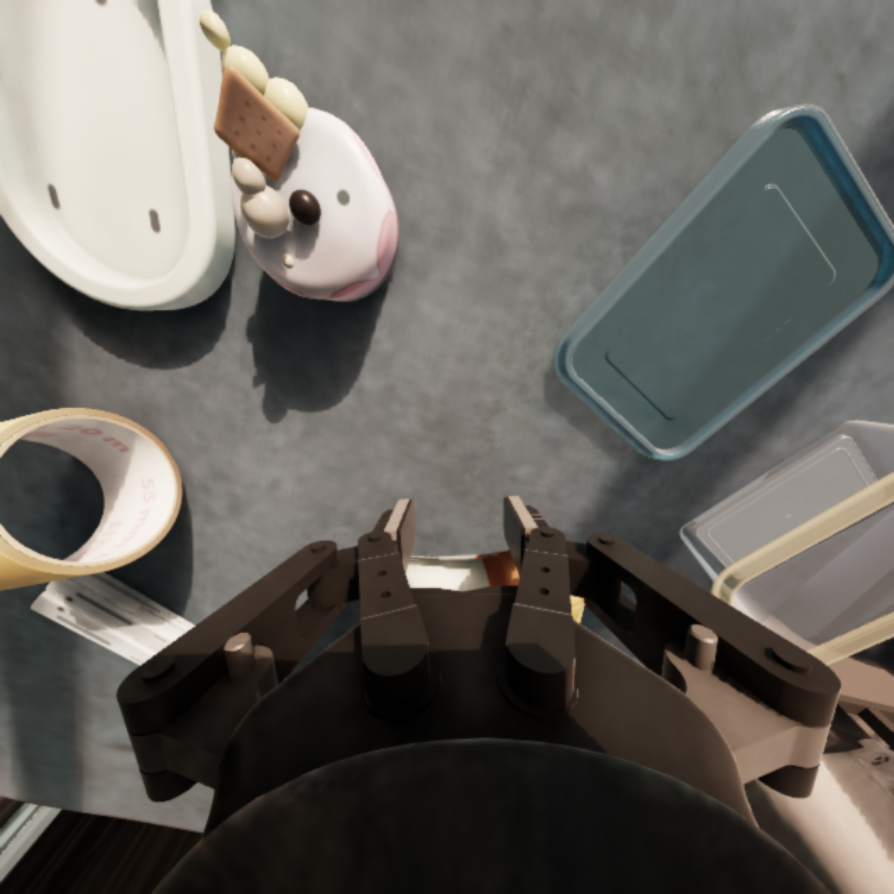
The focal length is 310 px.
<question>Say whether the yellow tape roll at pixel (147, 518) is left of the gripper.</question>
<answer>Yes</answer>
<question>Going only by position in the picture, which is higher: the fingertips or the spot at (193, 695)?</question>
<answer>The fingertips</answer>
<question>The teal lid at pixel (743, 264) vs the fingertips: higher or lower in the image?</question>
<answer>Higher</answer>
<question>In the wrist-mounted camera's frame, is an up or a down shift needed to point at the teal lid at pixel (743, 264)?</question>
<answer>up</answer>
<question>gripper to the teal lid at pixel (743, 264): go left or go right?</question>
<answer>right</answer>
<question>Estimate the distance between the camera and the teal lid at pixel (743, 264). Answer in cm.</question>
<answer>15.4</answer>
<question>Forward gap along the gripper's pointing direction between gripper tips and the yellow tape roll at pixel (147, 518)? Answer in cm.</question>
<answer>4.1</answer>
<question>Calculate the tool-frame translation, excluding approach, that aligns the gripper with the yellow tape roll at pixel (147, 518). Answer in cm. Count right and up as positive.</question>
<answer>(-20.3, -2.1)</answer>
